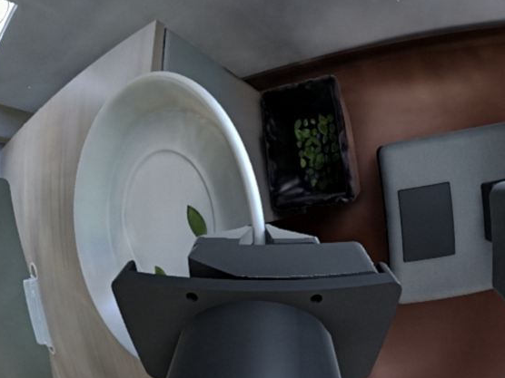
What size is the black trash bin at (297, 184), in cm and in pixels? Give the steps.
Actual span: about 31.1 cm
Edge pixels: (302, 82), (317, 205)
Apparent span = sqrt((317 - 302)^2 + (205 - 82)^2) = 124 px
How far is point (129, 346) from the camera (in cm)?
21.8
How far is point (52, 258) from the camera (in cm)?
47.4
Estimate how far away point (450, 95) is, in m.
0.79
